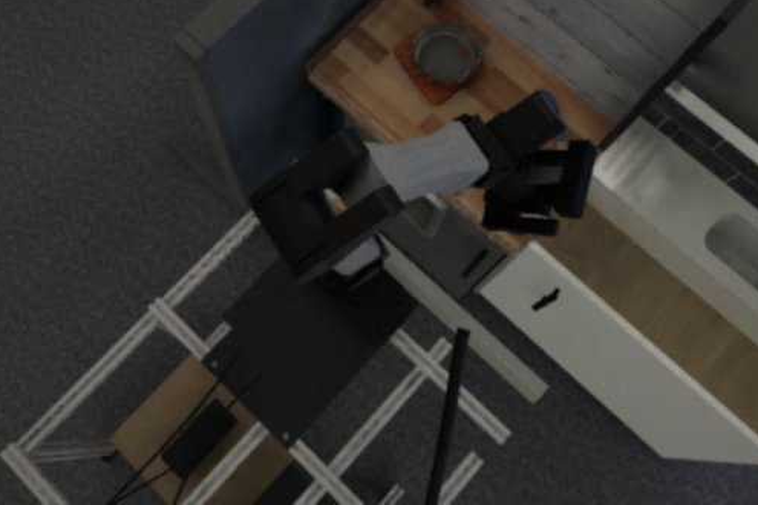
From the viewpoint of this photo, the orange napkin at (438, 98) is 1.25 m away.
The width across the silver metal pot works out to 0.10 m.
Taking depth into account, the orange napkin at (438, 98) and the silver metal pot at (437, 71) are 0.04 m apart.
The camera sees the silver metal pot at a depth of 1.27 m.
